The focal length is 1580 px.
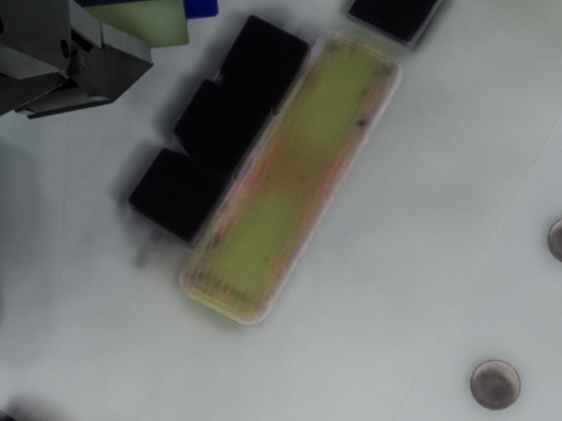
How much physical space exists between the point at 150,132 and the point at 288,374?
90mm

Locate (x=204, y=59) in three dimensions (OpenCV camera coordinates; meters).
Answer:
(-0.025, -0.049, 0.513)

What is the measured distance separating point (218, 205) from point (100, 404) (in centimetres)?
7.1

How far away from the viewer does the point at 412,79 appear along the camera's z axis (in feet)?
1.670

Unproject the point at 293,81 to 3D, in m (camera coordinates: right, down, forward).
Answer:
(0.004, -0.041, 0.503)

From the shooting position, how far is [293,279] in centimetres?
49.2

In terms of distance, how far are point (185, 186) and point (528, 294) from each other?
0.112 metres

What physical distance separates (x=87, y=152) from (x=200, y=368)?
0.260ft

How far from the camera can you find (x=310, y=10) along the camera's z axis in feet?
1.695

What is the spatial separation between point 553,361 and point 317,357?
0.237 ft

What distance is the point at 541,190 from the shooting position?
0.498 meters

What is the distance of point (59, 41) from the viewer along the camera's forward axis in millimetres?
379

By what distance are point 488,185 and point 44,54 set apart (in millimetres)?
179

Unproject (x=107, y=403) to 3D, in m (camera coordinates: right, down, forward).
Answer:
(-0.053, 0.059, 0.483)

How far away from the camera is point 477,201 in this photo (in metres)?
0.497

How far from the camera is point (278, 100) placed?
498 millimetres

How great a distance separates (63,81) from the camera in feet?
1.392

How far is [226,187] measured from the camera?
1.614 feet
